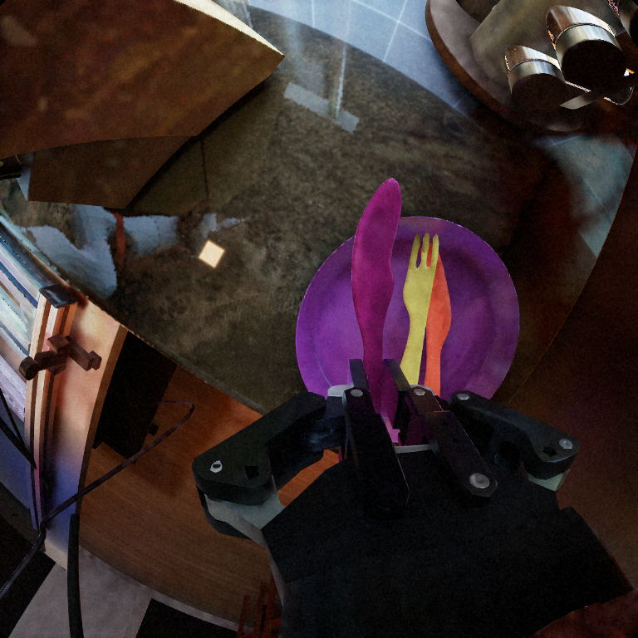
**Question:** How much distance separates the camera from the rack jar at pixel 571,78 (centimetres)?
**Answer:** 9.6 cm.

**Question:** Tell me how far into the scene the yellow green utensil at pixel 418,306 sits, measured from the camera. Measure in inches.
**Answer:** 9.0 in.

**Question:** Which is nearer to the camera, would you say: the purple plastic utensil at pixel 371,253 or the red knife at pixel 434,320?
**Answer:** The purple plastic utensil.

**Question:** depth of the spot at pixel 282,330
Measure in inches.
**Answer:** 9.7 in.

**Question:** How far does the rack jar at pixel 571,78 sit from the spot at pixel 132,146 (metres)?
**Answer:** 0.280 m.

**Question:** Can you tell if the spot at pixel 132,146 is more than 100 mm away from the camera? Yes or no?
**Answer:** Yes.

